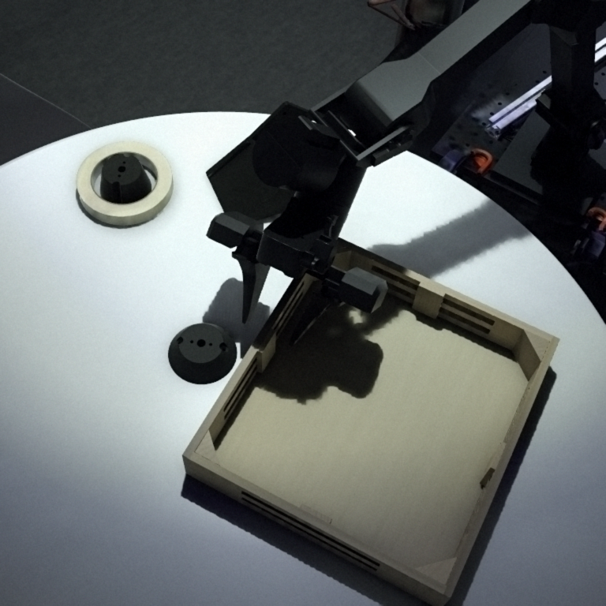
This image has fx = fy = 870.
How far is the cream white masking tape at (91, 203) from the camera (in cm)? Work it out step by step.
Actual span ≈ 11.4 cm
Edges: (76, 183), (173, 183)
Span in the image = 173 - 76 = 97 px
Distance from the camera = focal length * actual span / span in the image = 870 * 11.4 / 97 = 102.2 cm
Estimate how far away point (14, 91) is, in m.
1.499
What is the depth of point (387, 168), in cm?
108.0
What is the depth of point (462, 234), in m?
1.034
